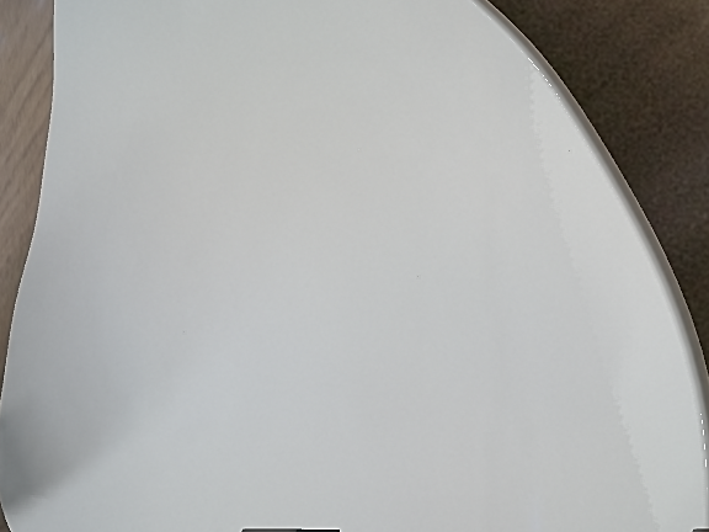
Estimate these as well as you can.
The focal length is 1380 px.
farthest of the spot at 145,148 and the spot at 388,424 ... The spot at 145,148.
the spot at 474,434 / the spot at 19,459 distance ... 18 centimeters.
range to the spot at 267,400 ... 28 centimeters.
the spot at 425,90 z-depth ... 21 centimeters.
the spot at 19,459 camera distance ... 36 centimeters.
